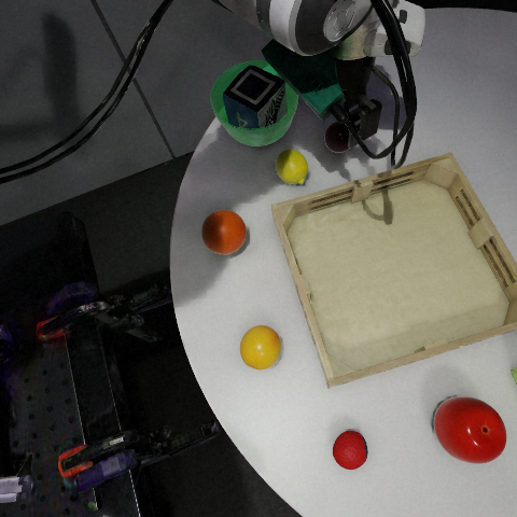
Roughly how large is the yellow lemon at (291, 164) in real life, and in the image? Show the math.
Actual size ~ 5.6 cm
Edges: (291, 149), (291, 184)
Apparent size = 184 - 149 = 35 px
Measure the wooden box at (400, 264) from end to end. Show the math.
Actual size ~ 30.3 cm
Edges: (298, 297), (499, 234)
Apparent size = sqrt((499 - 298)**2 + (297 - 234)**2) = 211 px
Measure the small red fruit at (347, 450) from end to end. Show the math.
Actual size ~ 4.4 cm
Edges: (332, 450), (368, 450)
Apparent size = 368 - 332 = 36 px
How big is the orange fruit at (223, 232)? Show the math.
Actual size ~ 6.9 cm
Edges: (201, 232), (246, 232)
Apparent size = 246 - 201 = 45 px
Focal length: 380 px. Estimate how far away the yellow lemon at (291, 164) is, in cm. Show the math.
Depth = focal length * actual size / apparent size = 380 * 5.6 / 35 = 60.8 cm
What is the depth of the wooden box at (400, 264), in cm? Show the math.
Depth = focal length * actual size / apparent size = 380 * 30.3 / 211 = 54.6 cm
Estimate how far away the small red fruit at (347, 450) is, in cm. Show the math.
Depth = focal length * actual size / apparent size = 380 * 4.4 / 36 = 46.4 cm
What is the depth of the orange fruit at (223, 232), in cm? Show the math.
Depth = focal length * actual size / apparent size = 380 * 6.9 / 45 = 58.3 cm
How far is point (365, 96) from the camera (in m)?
0.541
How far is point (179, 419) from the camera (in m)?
1.244
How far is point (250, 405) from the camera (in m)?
0.539
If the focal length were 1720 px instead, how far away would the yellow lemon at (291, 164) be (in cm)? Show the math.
Depth = focal length * actual size / apparent size = 1720 * 5.6 / 35 = 275.2 cm
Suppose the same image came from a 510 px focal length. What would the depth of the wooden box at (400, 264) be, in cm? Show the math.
Depth = focal length * actual size / apparent size = 510 * 30.3 / 211 = 73.2 cm
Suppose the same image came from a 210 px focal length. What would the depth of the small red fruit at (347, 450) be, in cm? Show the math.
Depth = focal length * actual size / apparent size = 210 * 4.4 / 36 = 25.7 cm
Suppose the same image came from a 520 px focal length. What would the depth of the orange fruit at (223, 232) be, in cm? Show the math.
Depth = focal length * actual size / apparent size = 520 * 6.9 / 45 = 79.7 cm
